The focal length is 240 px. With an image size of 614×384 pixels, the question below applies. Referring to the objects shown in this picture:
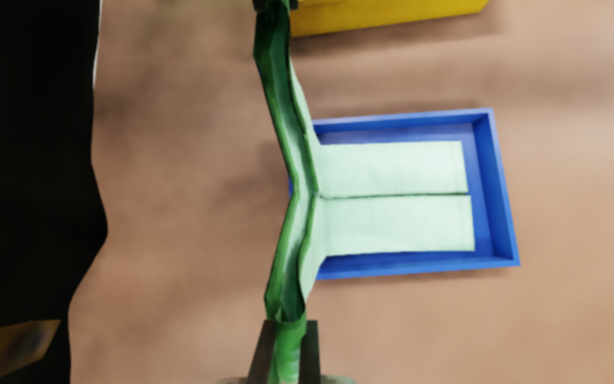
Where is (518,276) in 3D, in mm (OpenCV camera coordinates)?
(314, 126, 353)

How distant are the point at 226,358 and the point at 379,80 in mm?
489

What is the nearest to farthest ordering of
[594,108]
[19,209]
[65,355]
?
[19,209]
[65,355]
[594,108]

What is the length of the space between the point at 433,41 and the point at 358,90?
0.512ft

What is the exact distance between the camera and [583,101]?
387 millimetres

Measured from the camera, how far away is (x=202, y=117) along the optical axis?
0.388 meters

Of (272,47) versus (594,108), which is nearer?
(272,47)

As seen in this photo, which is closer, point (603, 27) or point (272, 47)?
point (272, 47)

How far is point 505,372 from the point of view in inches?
13.24

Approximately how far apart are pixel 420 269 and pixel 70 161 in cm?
51.7

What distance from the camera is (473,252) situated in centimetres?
35.3

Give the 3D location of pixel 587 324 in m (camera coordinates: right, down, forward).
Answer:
(0.406, 0.191, 0.344)

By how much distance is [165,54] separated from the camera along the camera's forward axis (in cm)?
40.3

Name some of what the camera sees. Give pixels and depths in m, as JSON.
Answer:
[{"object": "shirt", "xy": [396, 176], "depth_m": 0.359}, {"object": "blue container", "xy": [483, 189], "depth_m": 0.364}]

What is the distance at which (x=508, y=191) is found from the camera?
36.9 cm

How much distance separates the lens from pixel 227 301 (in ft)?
1.152

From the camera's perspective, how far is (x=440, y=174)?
0.358m

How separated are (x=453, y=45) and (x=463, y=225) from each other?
0.988 feet
